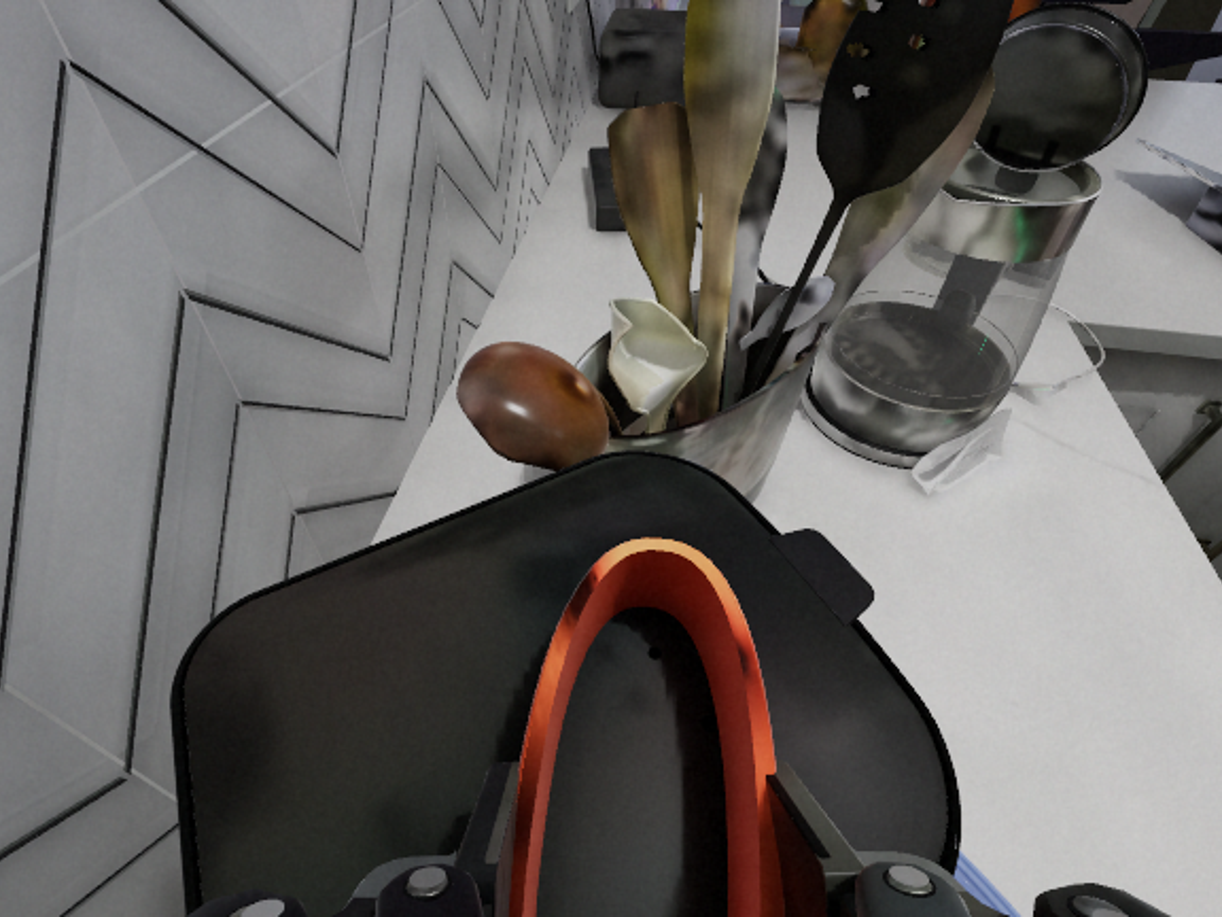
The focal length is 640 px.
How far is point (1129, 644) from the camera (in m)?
0.443
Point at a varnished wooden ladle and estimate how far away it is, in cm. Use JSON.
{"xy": [527, 383], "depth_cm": 26.3}
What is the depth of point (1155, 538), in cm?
50.6
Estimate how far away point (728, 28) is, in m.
0.325
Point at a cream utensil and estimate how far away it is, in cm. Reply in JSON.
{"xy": [641, 353], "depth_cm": 40.4}
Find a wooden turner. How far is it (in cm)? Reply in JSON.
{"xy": [665, 230], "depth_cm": 39.2}
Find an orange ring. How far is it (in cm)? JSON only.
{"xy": [730, 656], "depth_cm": 13.2}
